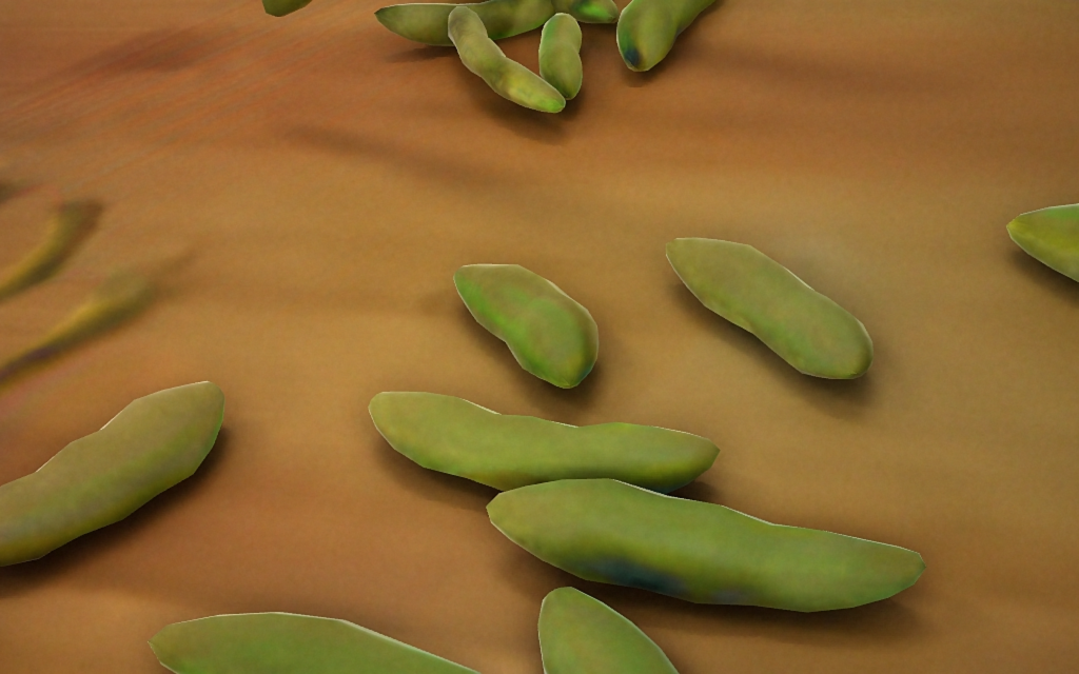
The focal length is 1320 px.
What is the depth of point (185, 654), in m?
0.139
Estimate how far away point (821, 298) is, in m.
0.178
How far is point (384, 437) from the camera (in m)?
0.172
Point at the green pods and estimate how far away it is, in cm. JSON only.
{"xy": [558, 66], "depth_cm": 25.4}
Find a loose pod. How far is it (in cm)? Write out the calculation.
Location: (108, 478)
Edges: (84, 436), (132, 511)
Span in pixels = √((132 − 84)² + (511 − 436)²) = 89 px
Physical span ≈ 1.2 cm
Distance = focal length × physical span / span in pixels = 1320 × 1.2 / 89 = 17.8 cm
